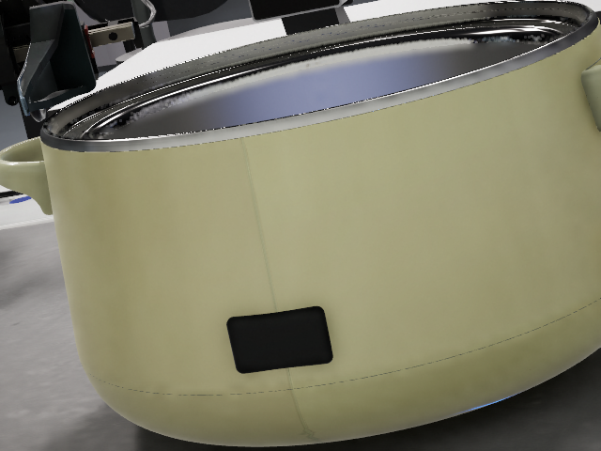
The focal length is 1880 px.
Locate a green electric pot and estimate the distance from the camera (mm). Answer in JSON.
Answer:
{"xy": [380, 259], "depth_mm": 682}

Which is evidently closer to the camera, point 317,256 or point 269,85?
point 317,256

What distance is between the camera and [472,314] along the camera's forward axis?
69.1cm

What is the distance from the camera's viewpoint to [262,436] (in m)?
0.713

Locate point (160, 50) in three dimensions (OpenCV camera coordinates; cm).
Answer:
(-13.3, -16.5, 177.5)

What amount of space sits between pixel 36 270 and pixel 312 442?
1.540ft

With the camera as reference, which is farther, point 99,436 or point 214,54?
point 214,54

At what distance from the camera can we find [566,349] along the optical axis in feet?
2.351

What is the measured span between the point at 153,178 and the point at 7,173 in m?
0.129

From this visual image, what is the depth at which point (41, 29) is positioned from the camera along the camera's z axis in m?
1.124

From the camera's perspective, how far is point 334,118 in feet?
2.211

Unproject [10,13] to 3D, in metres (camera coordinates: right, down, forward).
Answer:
(-0.179, -0.131, 1.158)

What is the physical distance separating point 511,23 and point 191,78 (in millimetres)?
153

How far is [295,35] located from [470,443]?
0.268 metres

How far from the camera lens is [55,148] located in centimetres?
74.3

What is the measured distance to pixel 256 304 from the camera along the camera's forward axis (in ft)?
2.266

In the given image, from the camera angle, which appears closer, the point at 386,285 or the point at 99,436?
the point at 386,285

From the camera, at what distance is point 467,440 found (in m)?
0.712
